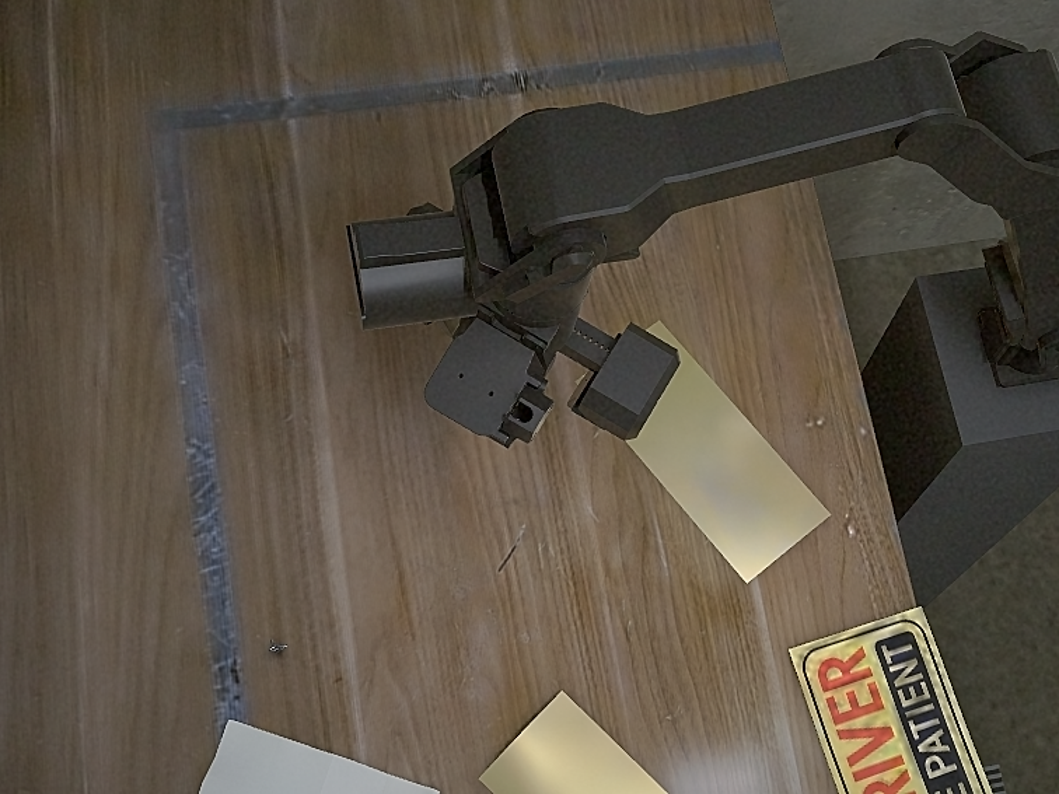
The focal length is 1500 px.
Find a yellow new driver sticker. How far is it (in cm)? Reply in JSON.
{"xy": [881, 681], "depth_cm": 103.8}
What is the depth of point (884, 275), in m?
2.13
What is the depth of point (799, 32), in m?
1.59
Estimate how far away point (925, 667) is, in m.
1.04
